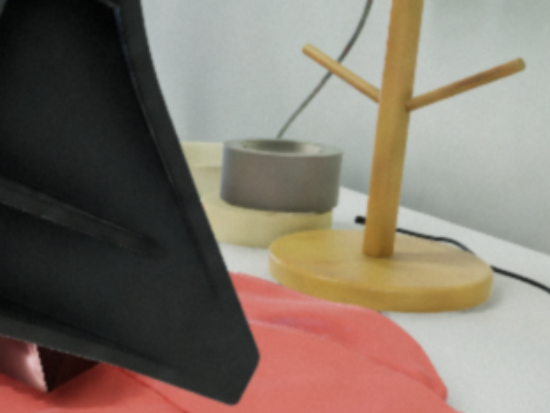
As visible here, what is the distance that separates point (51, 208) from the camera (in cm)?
15.5

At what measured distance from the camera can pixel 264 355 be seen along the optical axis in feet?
1.498

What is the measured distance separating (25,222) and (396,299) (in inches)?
18.13

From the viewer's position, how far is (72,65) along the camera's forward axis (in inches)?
6.27

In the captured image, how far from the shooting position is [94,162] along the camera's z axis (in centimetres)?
16.4

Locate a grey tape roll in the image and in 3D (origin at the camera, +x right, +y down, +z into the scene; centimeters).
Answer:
[246, 171], at (-2.4, -2.9, 74.6)

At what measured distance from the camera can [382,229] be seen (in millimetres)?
661

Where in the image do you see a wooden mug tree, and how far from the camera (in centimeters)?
(375, 255), 66.6 centimeters

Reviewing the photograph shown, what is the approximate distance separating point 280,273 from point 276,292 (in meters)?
0.091

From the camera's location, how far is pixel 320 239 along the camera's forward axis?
71.0 centimetres

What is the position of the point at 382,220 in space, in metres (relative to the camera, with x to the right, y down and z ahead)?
(0.076, 0.011, 0.660)

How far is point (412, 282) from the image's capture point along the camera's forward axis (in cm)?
61.6

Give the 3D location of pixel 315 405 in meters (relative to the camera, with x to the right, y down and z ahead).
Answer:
(0.018, 0.090, 0.410)

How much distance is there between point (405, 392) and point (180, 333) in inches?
10.74

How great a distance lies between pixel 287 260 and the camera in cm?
64.2
